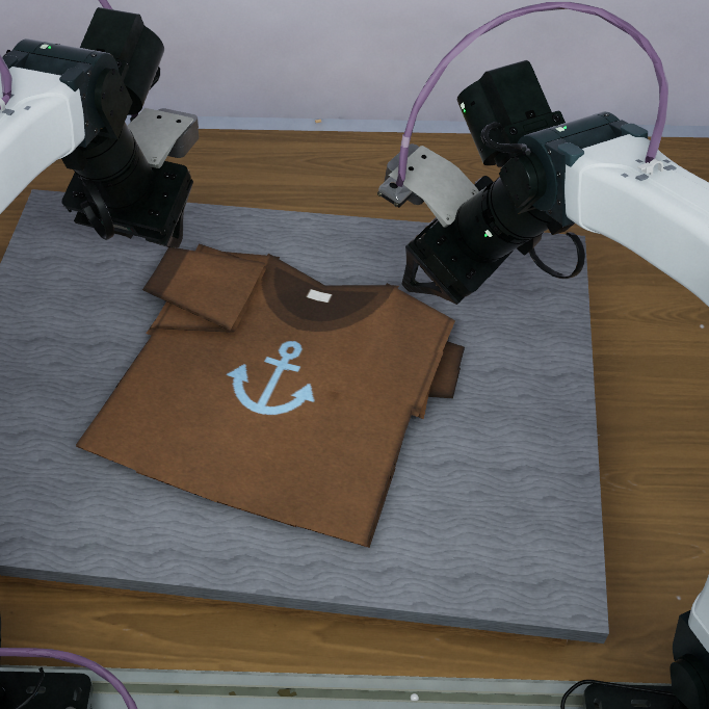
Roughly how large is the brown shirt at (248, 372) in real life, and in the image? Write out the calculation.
Physical size ~ 26.3 cm
Endpoints: (150, 336), (405, 430)
Size in pixels = sqrt((405 - 150)**2 + (430 - 336)**2) = 272 px
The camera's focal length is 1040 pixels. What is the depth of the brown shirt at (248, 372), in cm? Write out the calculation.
Distance from the camera = focal length * physical size / size in pixels = 1040 * 26.3 / 272 = 100.6 cm
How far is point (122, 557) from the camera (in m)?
0.865
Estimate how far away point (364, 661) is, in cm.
89.3
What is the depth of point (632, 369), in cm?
109.3
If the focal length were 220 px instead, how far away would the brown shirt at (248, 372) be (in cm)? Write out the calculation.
Distance from the camera = focal length * physical size / size in pixels = 220 * 26.3 / 272 = 21.3 cm
